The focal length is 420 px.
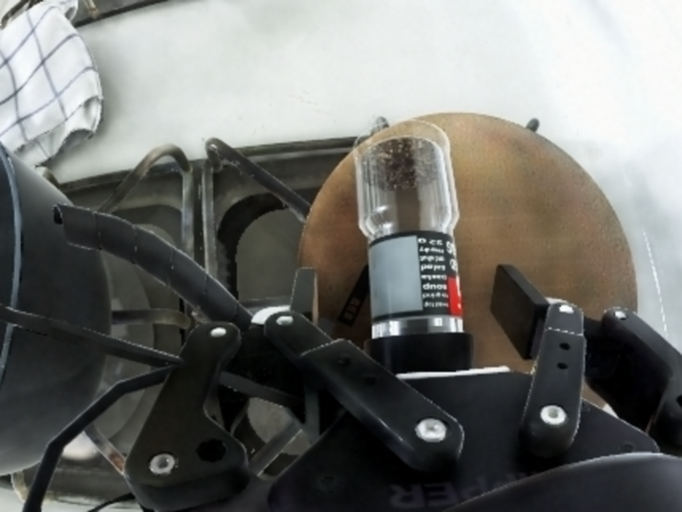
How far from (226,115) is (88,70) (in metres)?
0.111

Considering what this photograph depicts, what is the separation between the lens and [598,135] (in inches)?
10.01

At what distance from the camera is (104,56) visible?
28.5 centimetres

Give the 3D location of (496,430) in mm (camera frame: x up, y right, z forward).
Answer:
(-36, 33, 79)

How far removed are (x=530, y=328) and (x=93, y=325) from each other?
0.170 m

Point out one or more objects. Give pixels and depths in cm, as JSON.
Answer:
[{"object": "glass spice jar", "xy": [414, 236], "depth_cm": 15.2}, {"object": "checkered white dish towel", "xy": [51, 67], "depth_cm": 24.8}]

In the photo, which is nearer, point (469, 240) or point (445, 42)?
point (469, 240)

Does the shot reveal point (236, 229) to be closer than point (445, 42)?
Yes

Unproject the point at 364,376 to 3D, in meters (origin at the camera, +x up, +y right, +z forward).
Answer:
(-0.025, 0.005, 0.086)

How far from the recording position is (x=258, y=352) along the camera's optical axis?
4.35 inches

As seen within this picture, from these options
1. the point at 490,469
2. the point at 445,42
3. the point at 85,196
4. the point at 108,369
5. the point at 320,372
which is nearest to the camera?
the point at 490,469

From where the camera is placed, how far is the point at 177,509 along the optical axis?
64mm

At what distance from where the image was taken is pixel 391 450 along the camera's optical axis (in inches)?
2.98

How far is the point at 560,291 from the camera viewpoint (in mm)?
187

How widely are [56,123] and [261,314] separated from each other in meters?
0.249

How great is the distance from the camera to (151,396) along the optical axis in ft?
0.772

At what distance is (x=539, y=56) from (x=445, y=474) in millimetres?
323

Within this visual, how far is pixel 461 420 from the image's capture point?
83 mm
